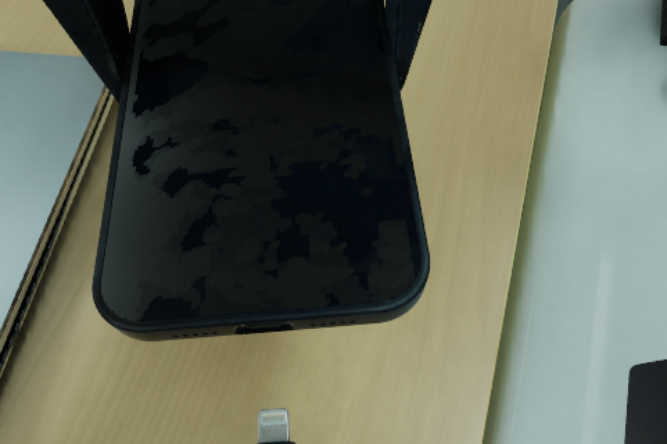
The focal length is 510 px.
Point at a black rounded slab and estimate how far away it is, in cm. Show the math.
Location: (271, 86)
Edges: (111, 159), (411, 159)
Apparent size = 411 - 111 = 300 px
Actual size ≈ 8.0 cm
Depth = focal length × actual size / apparent size = 510 × 8.0 / 300 = 13.6 cm
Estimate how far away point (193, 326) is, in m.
0.114
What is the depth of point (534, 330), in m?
0.240
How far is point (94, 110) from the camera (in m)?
0.271
